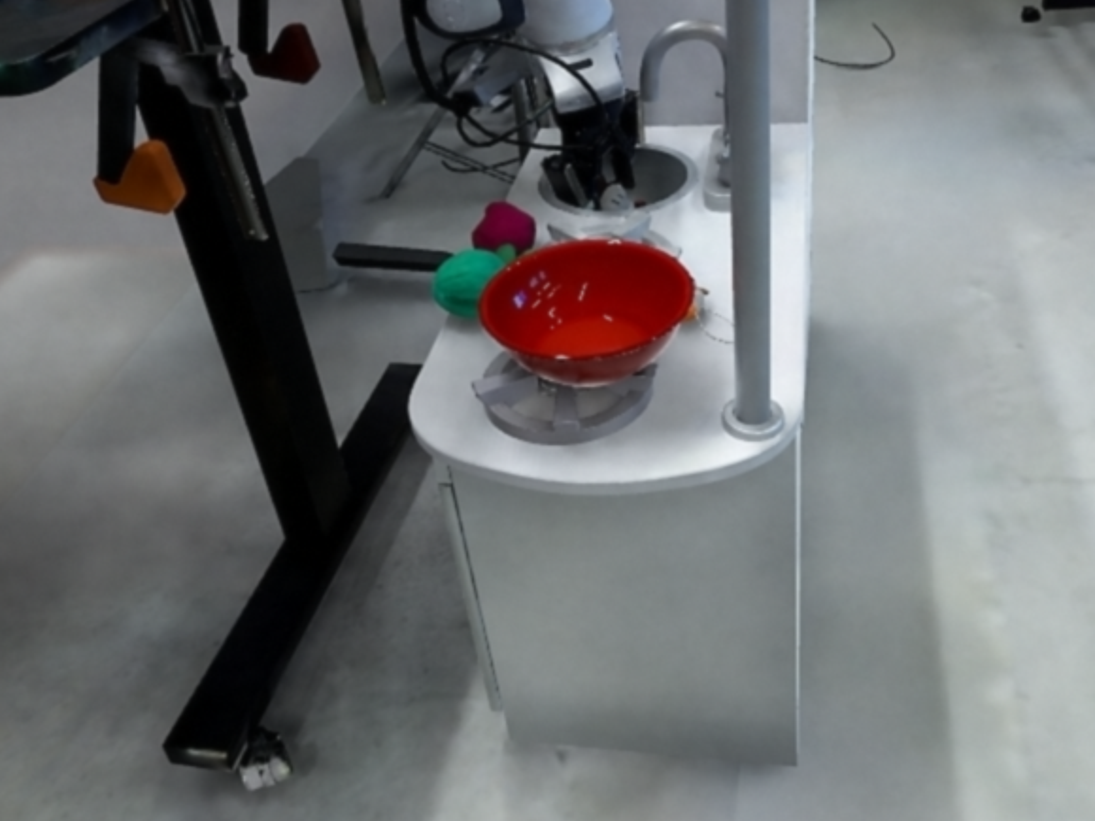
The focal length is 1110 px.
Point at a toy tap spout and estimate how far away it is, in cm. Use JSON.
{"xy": [657, 42], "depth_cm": 103.6}
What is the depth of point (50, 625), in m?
1.283
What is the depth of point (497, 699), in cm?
106.0
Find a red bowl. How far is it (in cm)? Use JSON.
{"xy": [535, 319], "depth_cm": 86.1}
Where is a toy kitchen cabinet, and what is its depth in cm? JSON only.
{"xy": [476, 619], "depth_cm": 100.0}
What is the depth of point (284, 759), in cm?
105.9
